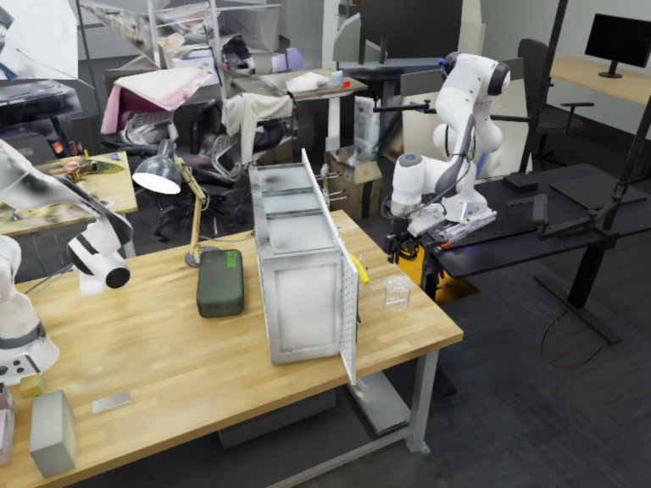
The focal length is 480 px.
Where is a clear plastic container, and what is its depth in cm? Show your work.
Pixel: (399, 300)
Edges: (384, 299), (409, 301)
Size in pixels = √((409 − 384)² + (301 − 299)²) = 25 px
True size ≈ 8.3 cm
Depth = focal length × true size ÷ size in pixels = 480 × 8.3 ÷ 25 = 159.4 cm
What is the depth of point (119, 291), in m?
1.753
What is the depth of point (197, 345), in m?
1.520
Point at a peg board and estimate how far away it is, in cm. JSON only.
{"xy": [301, 229], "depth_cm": 136.8}
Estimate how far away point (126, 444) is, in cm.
122.7
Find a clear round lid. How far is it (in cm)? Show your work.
Pixel: (392, 285)
Edges: (384, 283), (411, 283)
Size in pixels = 411 − 384 = 27 px
True size ≈ 9.1 cm
Depth = focal length × true size ÷ size in pixels = 480 × 9.1 ÷ 27 = 161.8 cm
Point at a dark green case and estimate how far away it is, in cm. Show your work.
Pixel: (213, 295)
Edges: (197, 283), (243, 283)
Size in pixels = 243 − 197 = 46 px
True size ≈ 15.7 cm
Depth = focal length × true size ÷ size in pixels = 480 × 15.7 ÷ 46 = 163.8 cm
